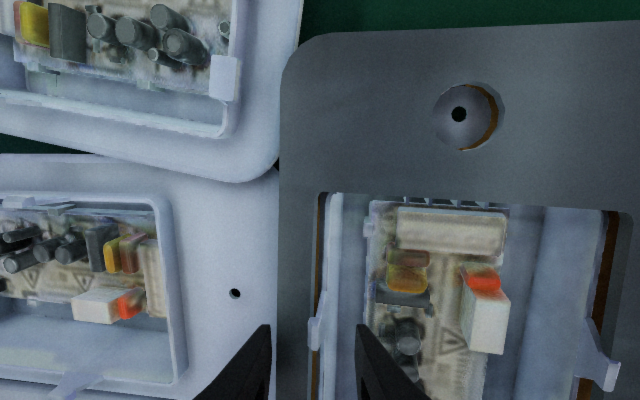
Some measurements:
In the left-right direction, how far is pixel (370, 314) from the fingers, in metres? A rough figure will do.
0.02 metres right.

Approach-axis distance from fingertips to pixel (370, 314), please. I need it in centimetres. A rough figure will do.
2 centimetres forward.

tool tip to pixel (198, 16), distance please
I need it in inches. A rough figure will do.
It's 5 inches.

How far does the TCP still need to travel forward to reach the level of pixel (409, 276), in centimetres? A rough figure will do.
Around 1 centimetre to go.

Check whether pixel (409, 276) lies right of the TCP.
yes

